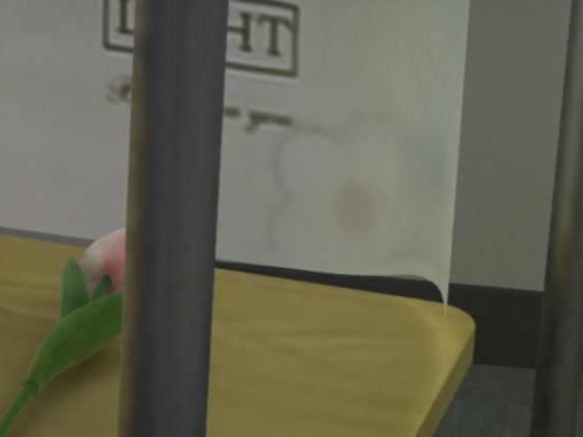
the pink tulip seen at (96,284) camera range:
1.41 metres
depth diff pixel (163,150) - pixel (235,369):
-0.64 metres
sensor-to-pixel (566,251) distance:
1.45 metres
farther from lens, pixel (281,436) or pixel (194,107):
Pixel (281,436)
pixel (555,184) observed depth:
1.45 metres
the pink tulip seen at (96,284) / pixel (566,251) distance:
0.22 metres
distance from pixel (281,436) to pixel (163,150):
0.59 metres
